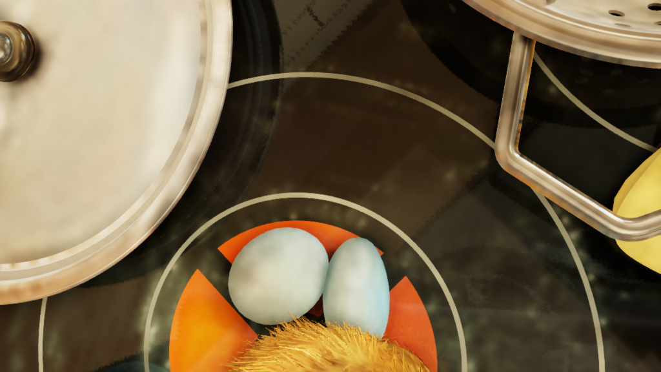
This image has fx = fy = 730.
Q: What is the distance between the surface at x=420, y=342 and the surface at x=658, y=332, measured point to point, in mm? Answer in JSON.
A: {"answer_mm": 41}
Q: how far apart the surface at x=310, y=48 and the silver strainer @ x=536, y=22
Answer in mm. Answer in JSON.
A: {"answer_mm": 52}
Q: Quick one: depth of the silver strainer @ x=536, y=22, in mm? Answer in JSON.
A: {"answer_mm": 98}
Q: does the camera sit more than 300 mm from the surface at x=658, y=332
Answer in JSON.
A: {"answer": false}
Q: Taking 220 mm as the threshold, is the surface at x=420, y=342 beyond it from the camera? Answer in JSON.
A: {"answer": false}
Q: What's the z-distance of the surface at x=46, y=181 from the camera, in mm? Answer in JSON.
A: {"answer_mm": 137}
